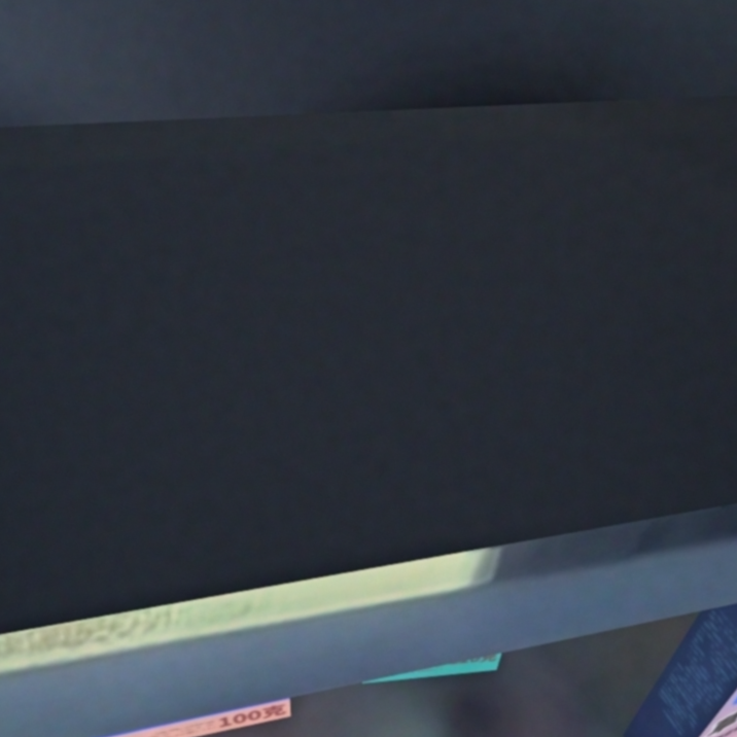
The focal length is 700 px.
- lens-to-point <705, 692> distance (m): 0.30
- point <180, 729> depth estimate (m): 0.35
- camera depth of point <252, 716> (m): 0.35
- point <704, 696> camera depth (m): 0.30
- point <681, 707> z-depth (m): 0.32
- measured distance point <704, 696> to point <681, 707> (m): 0.02
